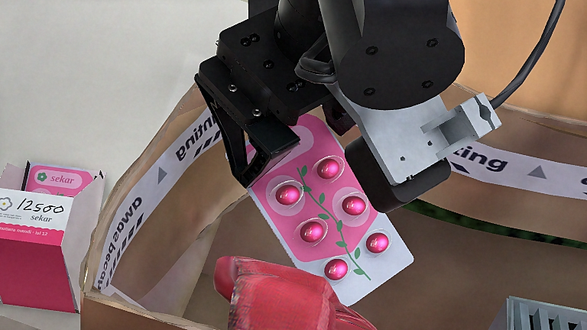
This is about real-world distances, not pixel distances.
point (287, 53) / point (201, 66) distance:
4.9 cm
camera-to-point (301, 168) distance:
68.2 cm
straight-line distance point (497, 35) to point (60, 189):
57.9 cm
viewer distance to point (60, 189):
118.4 cm
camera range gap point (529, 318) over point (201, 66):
22.2 cm
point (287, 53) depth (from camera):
58.3 cm
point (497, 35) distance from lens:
77.4 cm
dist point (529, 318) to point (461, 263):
10.2 cm
